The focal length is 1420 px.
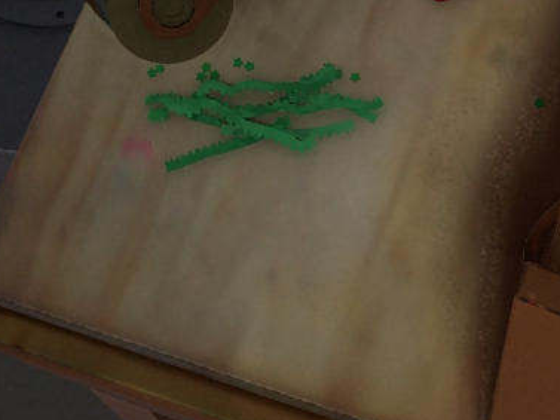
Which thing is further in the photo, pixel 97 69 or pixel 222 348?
pixel 97 69

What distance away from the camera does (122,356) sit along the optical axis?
892 millimetres

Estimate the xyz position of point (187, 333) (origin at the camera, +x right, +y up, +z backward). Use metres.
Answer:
(-0.059, -0.079, -0.914)

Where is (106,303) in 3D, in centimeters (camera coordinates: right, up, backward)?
(-11.3, -6.1, -92.6)

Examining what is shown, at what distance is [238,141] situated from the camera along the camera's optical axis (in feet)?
3.12

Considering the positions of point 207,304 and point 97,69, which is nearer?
point 207,304

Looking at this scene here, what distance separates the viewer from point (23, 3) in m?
1.50

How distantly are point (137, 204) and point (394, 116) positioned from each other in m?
0.18

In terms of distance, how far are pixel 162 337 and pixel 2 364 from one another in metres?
0.87

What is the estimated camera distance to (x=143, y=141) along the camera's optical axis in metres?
0.96

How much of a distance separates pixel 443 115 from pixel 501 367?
390mm

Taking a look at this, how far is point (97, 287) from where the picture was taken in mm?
930

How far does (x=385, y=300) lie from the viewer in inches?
35.73

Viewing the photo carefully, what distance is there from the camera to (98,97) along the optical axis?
97.5cm

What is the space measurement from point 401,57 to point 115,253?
234mm

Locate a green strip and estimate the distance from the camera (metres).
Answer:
(334, 73), 0.958 metres

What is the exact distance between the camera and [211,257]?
92.9 cm
